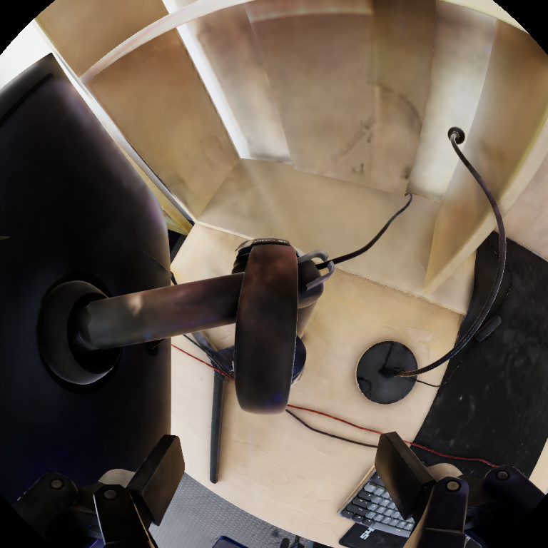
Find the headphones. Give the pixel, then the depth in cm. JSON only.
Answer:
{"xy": [260, 314], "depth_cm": 17.3}

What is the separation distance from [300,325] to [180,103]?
1.732ft

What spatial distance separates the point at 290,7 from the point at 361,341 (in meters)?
0.608

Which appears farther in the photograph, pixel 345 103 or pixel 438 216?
pixel 438 216

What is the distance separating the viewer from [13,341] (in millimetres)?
99

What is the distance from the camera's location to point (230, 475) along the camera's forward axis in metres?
0.381

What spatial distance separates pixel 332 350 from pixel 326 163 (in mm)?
429

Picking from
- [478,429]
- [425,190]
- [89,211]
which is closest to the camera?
[89,211]

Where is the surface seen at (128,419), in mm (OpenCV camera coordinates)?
(-173, 173, 215)

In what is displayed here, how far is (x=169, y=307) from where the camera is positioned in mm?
177

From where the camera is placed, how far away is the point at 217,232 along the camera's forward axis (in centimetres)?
61.8

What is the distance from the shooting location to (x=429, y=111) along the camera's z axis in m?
0.319

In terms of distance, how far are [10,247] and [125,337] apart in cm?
12.6

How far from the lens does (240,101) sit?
20.00 inches

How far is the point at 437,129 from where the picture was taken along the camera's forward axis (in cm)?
34.4

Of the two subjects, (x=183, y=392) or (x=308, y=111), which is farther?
(x=183, y=392)

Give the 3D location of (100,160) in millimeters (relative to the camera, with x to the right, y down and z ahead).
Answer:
(-226, -147, 233)

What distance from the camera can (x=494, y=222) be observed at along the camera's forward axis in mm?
185

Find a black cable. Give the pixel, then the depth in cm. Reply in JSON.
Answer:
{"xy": [342, 258], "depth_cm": 23.7}
